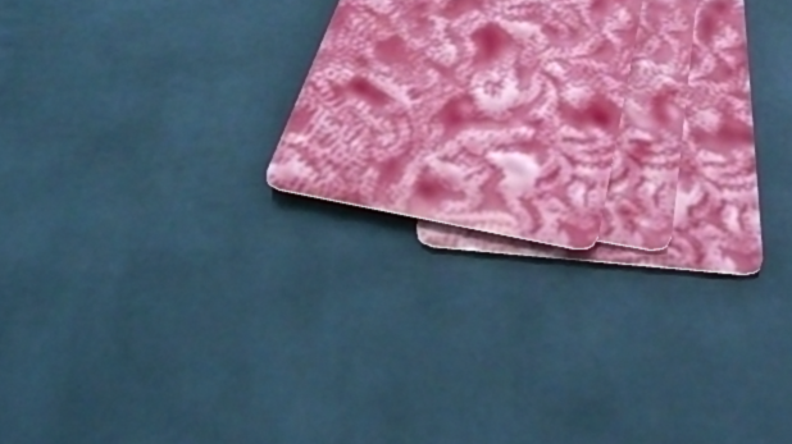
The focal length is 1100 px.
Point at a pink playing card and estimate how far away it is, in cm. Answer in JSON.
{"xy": [527, 28], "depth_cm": 20.7}
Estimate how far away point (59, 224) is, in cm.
18.6
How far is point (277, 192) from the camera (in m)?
0.19
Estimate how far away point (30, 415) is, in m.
0.17
